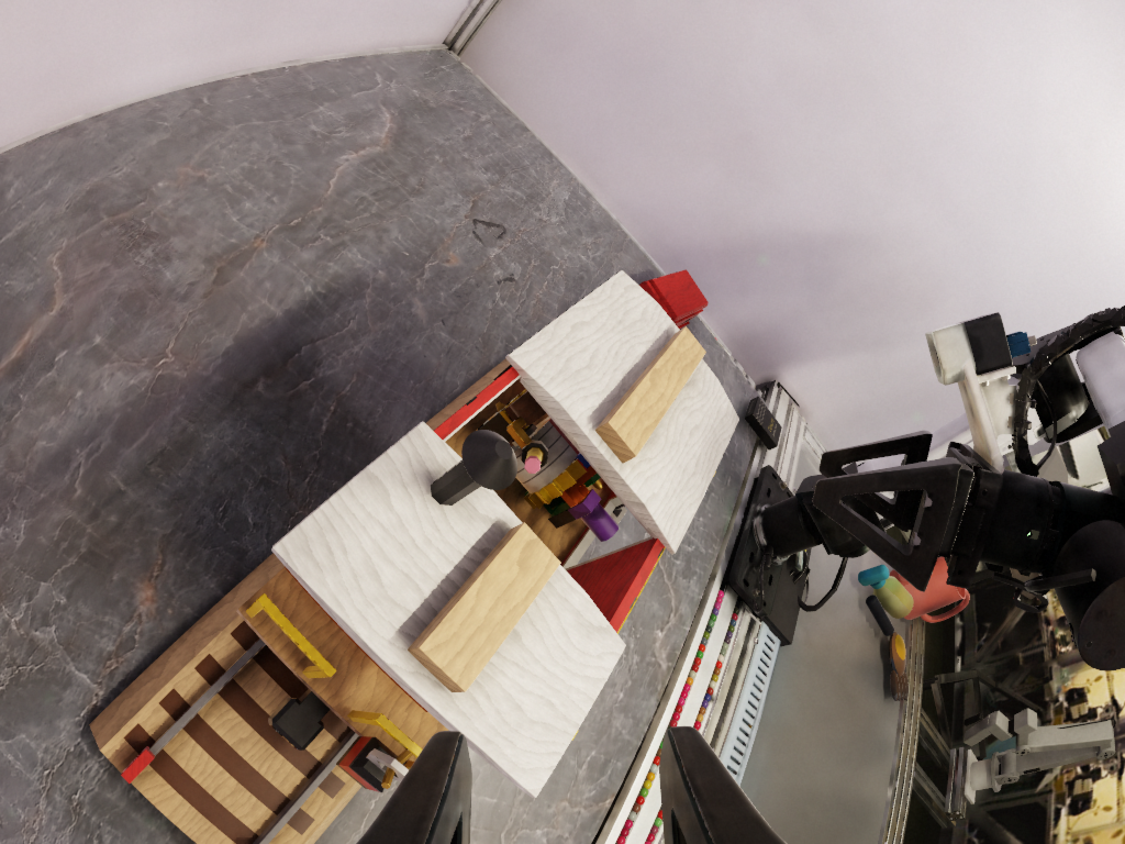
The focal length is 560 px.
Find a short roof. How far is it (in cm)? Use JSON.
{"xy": [437, 585], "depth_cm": 17.2}
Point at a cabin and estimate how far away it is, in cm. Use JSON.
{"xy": [500, 384], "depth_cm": 23.6}
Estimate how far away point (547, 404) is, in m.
0.246
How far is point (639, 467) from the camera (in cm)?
25.7
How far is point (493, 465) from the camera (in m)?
0.161
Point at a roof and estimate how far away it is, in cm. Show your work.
Pixel: (612, 343)
Endpoints: (565, 310), (710, 481)
Span in pixels = √((710 − 565)² + (481 − 310)²) = 224 px
Actual span ≈ 11.9 cm
Depth = focal length × actual span / span in pixels = 560 × 11.9 / 224 = 29.8 cm
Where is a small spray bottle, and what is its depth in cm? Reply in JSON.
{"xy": [880, 580], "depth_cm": 73.1}
